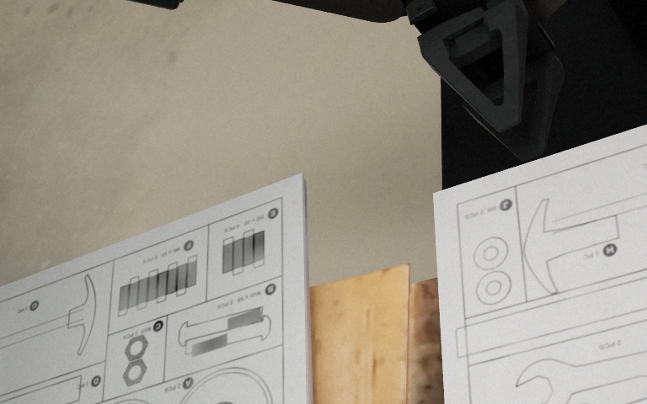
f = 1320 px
Please determine whether the spot at pixel (462, 107) is closer to the camera than the spot at pixel (70, 337).
no
Length of the straight line joining the spot at pixel (484, 167) and the spot at pixel (195, 355)? Use centimetres. Reply in plain English.
My estimate is 64.9 cm.
From this vantage point, how far off is the spot at pixel (484, 167)? Use centimetres. Reply in plain English.
About 141.2 cm.
Does the camera see the spot at pixel (594, 65) from a shorter distance than the spot at pixel (497, 204)?
no
Let me know whether the spot at pixel (570, 229) is farther from the camera than 100 cm.
no
what depth is the spot at pixel (195, 355) at
Use centimetres. Reply in plain English.
83.0 cm or so.
